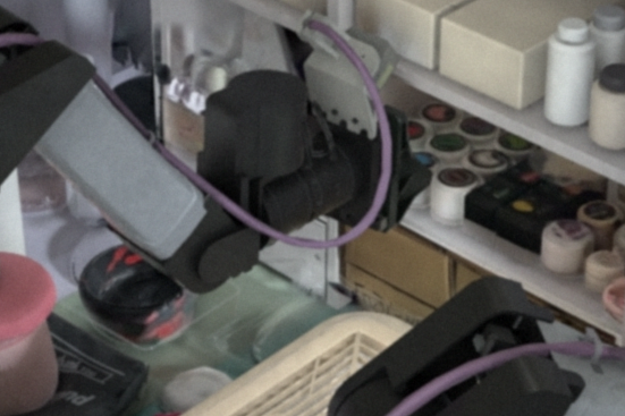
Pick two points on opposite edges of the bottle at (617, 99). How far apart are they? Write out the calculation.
Real size ≈ 6.2 cm
Edges: (613, 149), (620, 63)
Size in pixels = √((620 − 613)² + (149 − 63)²) = 86 px
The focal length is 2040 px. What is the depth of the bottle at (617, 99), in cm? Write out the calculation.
Depth = focal length × real size / size in pixels = 2040 × 6.2 / 86 = 147.1 cm
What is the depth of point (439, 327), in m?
0.985
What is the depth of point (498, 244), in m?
1.612
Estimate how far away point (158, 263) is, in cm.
140.6
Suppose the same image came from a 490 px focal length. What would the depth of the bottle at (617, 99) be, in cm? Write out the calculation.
Depth = focal length × real size / size in pixels = 490 × 6.2 / 86 = 35.3 cm
